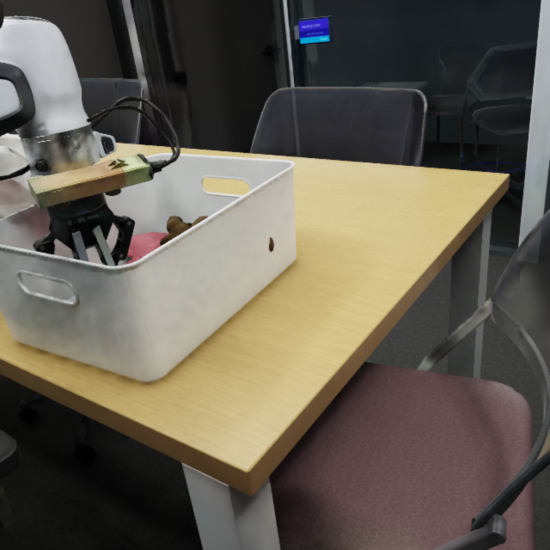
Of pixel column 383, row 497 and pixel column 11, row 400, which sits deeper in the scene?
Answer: Pixel column 11, row 400.
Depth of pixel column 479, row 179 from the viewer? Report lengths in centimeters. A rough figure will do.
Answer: ~116 centimeters.
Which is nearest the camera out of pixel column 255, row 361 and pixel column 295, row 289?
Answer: Pixel column 255, row 361.
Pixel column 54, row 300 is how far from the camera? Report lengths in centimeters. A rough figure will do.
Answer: ~67 centimeters.
